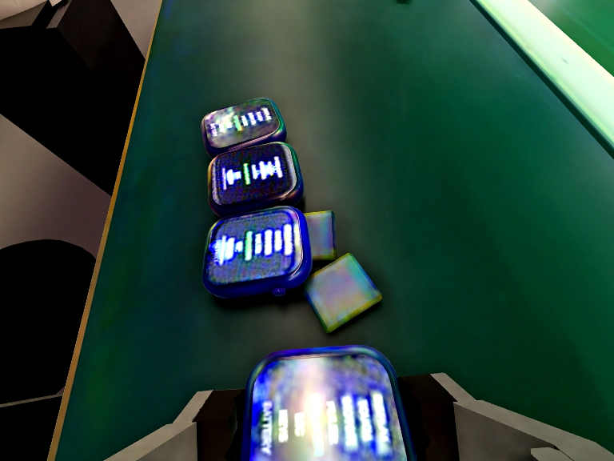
* **Euclidean distance the surface at (459, 74) to the surface at (581, 373) (inches):** 7.7
* **distance from camera to the smartwatch at (250, 185) (inches):** 4.9
* **depth of the surface at (311, 46) (inches):** 8.1
* **line length the smartwatch at (250, 185) to the surface at (193, 445) (inches):** 4.0
* **measured depth of the surface at (314, 120) (inches):** 6.6
* **the surface at (581, 373) distance from viewpoint (inches):** 3.9
* **the surface at (273, 358) camera range (inches):** 3.2
* **distance camera to the surface at (444, 286) (inches):** 4.6
